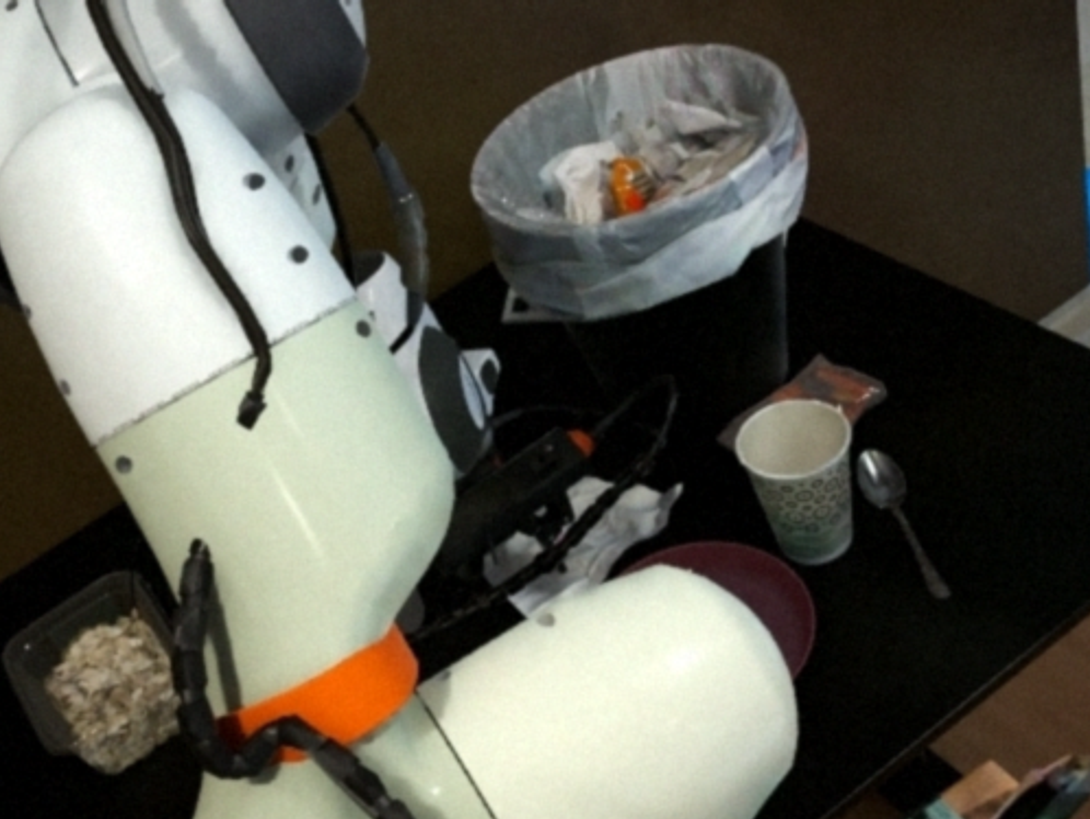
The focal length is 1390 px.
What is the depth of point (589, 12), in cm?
153.3
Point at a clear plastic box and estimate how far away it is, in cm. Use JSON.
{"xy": [117, 750], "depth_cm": 119.1}
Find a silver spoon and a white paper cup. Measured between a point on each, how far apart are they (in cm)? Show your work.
Silver spoon: pixel (883, 493), depth ~ 115.4 cm
White paper cup: pixel (815, 458), depth ~ 113.2 cm
Difference across the image ~ 6.9 cm
Depth difference = 115.4 - 113.2 = 2.2 cm
Total distance = sqrt(difference across the image**2 + depth difference**2) = sqrt(6.9**2 + 2.2**2) = 7.2 cm
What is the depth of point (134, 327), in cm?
45.3
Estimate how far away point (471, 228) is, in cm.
158.2
